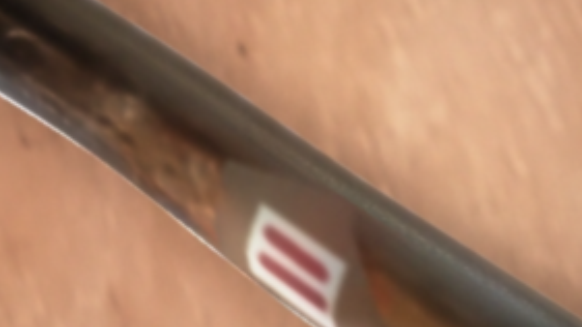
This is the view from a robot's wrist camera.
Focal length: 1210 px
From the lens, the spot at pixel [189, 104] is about 239 mm away.
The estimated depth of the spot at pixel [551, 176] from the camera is 226 mm.
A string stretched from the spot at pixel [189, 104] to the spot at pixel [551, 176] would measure 71 mm.
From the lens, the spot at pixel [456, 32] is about 234 mm away.
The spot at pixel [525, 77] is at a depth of 228 mm.
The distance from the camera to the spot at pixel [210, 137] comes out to 236 mm.
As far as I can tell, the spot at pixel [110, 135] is 246 mm from the camera.
